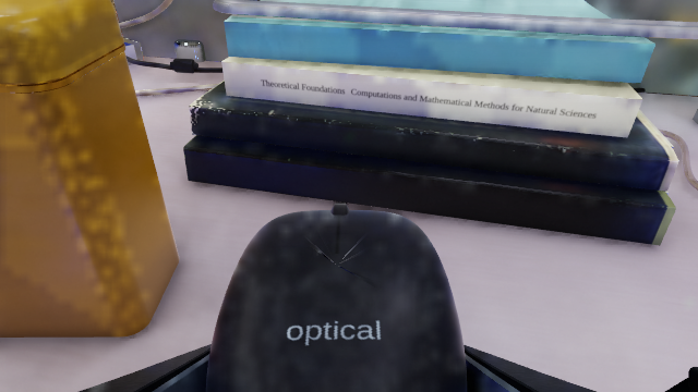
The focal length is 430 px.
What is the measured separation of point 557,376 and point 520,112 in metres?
0.144

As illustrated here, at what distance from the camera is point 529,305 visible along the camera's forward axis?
20.7cm

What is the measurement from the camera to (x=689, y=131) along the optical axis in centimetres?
37.7

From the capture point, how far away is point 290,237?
11.5 centimetres

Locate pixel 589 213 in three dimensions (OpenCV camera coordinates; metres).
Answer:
(0.134, 0.010, 0.242)

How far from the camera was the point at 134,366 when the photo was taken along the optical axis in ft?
0.580

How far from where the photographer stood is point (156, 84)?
1.496 ft

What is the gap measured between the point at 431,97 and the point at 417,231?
15.3 cm

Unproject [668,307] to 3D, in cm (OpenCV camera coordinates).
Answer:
(15.3, 5.3, 20.7)

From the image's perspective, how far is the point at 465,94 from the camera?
25.3cm

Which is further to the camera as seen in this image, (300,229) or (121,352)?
(121,352)

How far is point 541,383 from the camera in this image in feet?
0.253

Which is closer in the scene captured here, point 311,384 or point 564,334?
point 311,384

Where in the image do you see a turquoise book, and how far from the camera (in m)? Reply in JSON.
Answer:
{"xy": [470, 56], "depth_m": 0.254}

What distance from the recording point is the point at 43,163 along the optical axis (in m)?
0.141

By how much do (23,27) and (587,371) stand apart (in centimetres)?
23.0

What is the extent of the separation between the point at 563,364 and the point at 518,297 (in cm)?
3.7

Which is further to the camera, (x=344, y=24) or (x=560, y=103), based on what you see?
(x=344, y=24)
